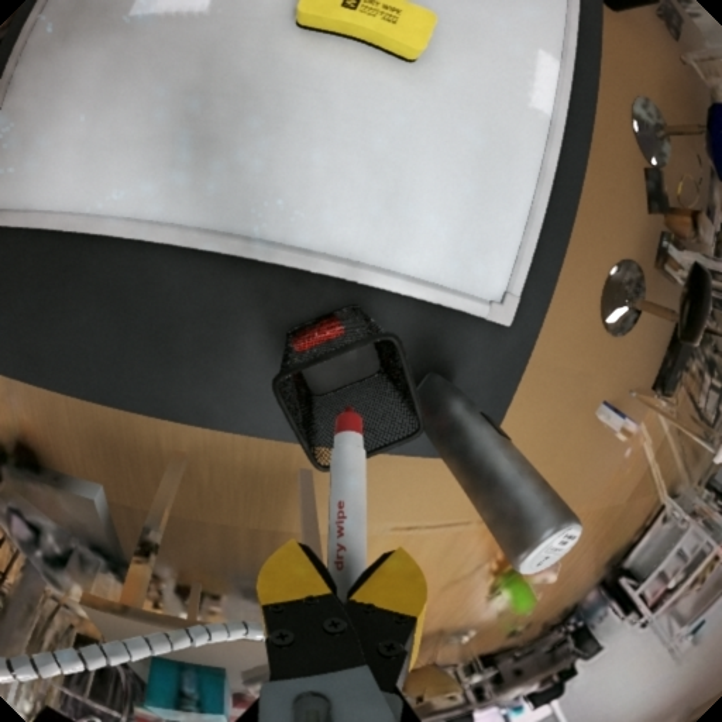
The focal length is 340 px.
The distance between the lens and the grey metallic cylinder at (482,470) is 21.0 centimeters.
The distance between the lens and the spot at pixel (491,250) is 28.8 centimeters.
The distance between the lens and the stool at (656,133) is 90.9 centimeters.
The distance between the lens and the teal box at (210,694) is 48.1 centimeters.
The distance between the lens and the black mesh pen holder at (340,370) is 31.2 centimeters.
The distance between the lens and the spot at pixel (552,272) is 31.9 centimeters.
